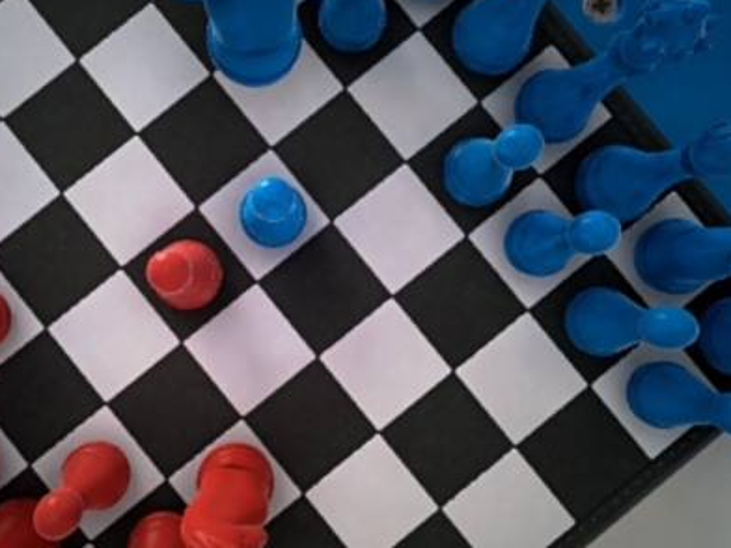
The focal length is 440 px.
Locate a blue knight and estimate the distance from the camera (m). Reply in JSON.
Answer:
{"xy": [252, 6], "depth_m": 0.065}

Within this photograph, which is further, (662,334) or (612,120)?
(612,120)

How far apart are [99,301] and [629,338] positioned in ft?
0.363

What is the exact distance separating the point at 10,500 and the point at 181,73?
0.337ft

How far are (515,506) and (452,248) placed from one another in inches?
2.33

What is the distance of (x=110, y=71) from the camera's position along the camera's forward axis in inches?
3.61

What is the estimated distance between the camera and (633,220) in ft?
0.380

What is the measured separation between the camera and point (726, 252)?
99 millimetres

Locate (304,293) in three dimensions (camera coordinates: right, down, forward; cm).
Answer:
(-1.5, 0.4, 9.9)

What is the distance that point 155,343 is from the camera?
0.092 metres

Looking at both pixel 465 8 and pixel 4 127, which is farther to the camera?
pixel 465 8

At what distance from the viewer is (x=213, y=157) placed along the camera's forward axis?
0.096m

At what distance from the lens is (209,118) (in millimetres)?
96

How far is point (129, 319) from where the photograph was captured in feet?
0.297

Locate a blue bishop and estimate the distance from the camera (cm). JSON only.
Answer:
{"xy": [633, 189], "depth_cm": 10.4}

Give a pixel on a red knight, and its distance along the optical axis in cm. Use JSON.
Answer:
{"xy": [215, 534], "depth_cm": 6.7}

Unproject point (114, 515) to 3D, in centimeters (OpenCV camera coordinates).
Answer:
(-5.6, 5.4, 8.8)

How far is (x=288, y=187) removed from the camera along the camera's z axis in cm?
7.8

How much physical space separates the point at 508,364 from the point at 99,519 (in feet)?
0.320
